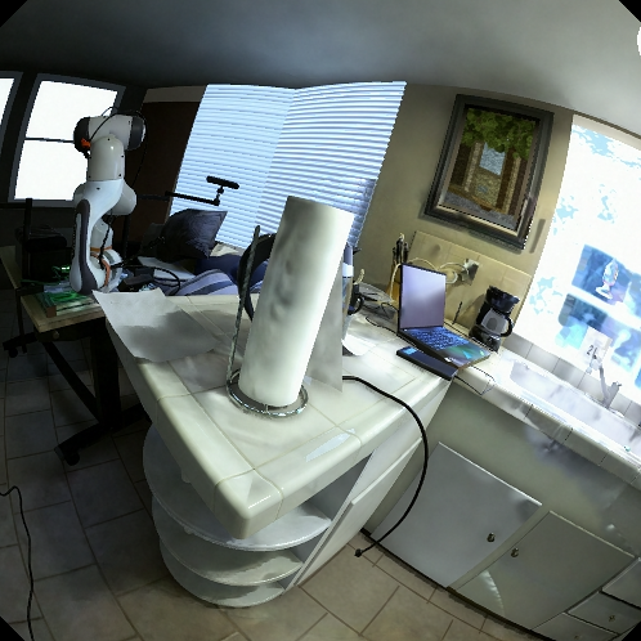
[request] Can you tell how far the coffee pot at (491, 323) is from the camera? I need it in centimetres. Roughly is fine. Answer in a sentence.
[reply] The distance between the lens and the coffee pot at (491, 323) is 112 centimeters.
[request] Using depth, how far is the point at (409, 59) from the laptop at (421, 308)? I need it in centimetres. Roughly is fine. Answer in a sentence.
[reply] The 3D distance between the point at (409, 59) and the laptop at (421, 308) comes to 133 centimeters.
[request] I'm checking: the metal paper towel holder at (286, 415) further than 27 centimeters from the camera? True or false?
[reply] true
